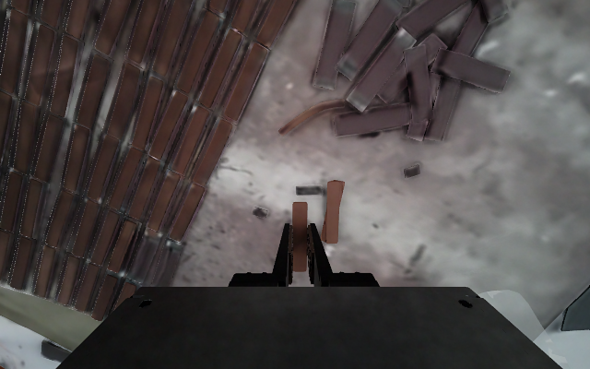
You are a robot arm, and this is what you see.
The dark rectangular strip located at (338,10) is how far from the camera (cm)? Round it. approx. 18 centimeters
For this image, determine the depth of pixel (162,74). Measure in cm. Round it. approx. 19 centimeters
What distance separates pixel (190,54) from the camera (cm)? Round it. approx. 19 centimeters
what is distance of pixel (93,106) to the camera
Measure in cm. Round it. approx. 20 centimeters
Is the camera closer to pixel (270,299) than to pixel (144,113)? yep
I'd like the distance from the camera to pixel (112,190). Measure in cm. Round it. approx. 22 centimeters
What is the distance between the camera and pixel (400,356) (cm)? Round it. approx. 7 centimeters
Pixel (93,106) is how far from pixel (144,113) (cm)? Round it. approx. 4 centimeters
